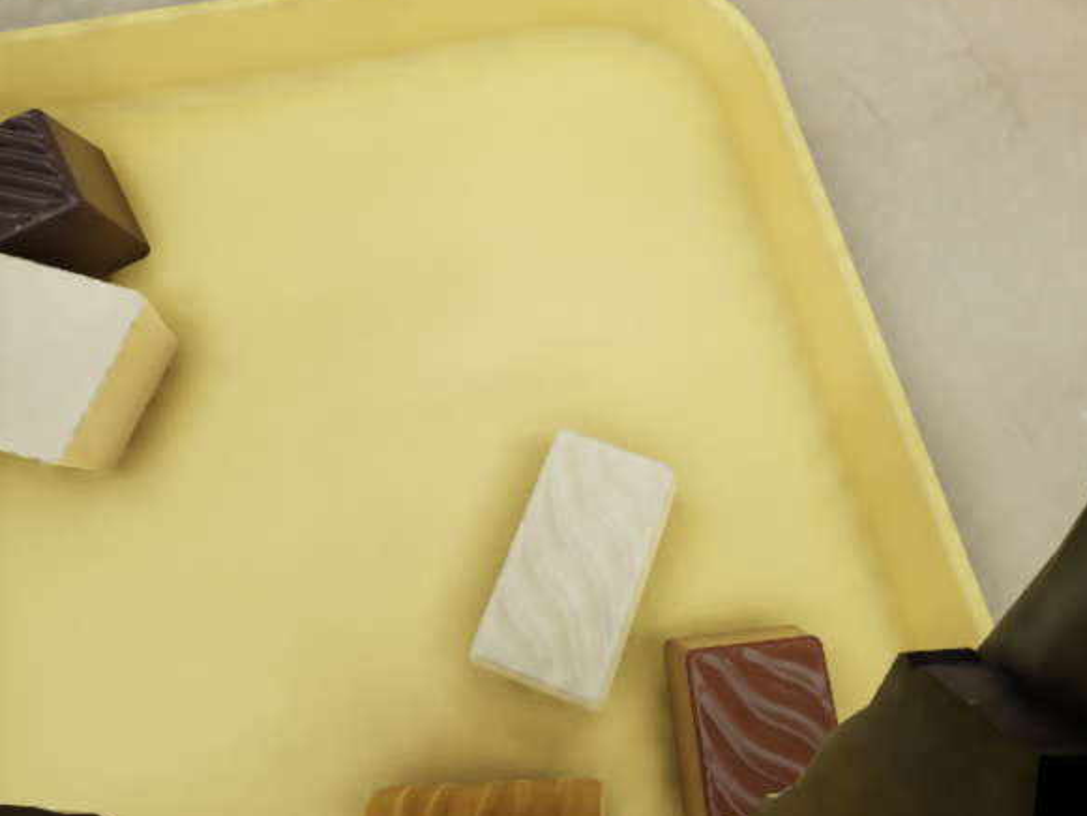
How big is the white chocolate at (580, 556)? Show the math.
Real size ≈ 3.3 cm
Edges: (533, 688), (620, 448)
Size in pixels = sqrt((620 - 533)^2 + (688 - 448)^2) = 255 px
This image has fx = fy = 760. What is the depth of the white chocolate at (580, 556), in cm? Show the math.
Depth = focal length * real size / size in pixels = 760 * 3.3 / 255 = 9.8 cm
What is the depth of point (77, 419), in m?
0.107
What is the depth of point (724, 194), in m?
0.139
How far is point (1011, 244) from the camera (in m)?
0.142
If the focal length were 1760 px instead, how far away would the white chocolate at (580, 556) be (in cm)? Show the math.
Depth = focal length * real size / size in pixels = 1760 * 3.3 / 255 = 22.8 cm
